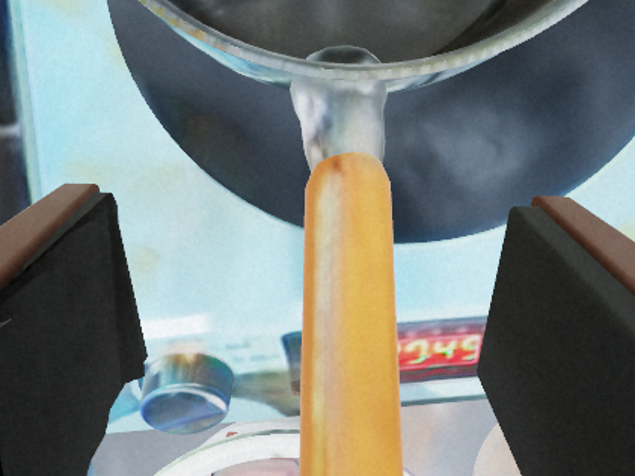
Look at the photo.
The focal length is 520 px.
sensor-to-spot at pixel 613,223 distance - 22.4 centimeters.
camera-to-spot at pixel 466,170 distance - 22.0 centimeters.
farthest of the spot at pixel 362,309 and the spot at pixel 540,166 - The spot at pixel 540,166.
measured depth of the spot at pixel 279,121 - 21.5 centimeters.
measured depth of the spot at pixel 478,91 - 21.7 centimeters.
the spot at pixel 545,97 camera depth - 21.8 centimeters.
